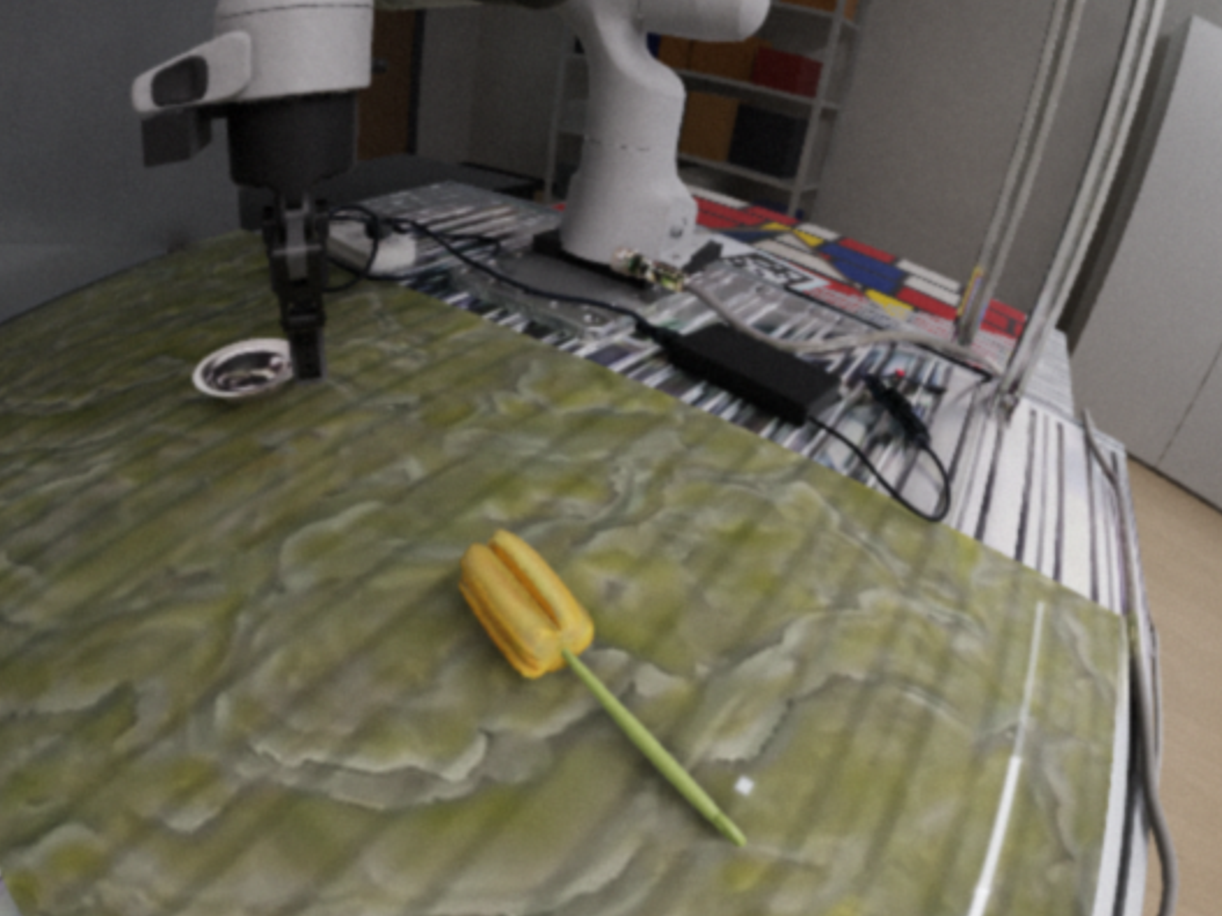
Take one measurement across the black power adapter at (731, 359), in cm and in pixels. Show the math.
Physical size ≈ 17.9 cm
Endpoints: (667, 327), (827, 407)
Size in pixels = √((827 − 667)² + (407 − 327)²) = 179 px
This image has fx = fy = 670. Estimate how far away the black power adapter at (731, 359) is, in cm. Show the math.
Depth = focal length × physical size ÷ size in pixels = 670 × 17.9 ÷ 179 = 67.0 cm
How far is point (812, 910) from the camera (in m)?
0.262
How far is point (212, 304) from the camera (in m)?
0.631
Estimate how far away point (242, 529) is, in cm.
38.9
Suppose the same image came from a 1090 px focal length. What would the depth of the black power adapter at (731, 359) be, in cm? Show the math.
Depth = focal length × physical size ÷ size in pixels = 1090 × 17.9 ÷ 179 = 109.0 cm
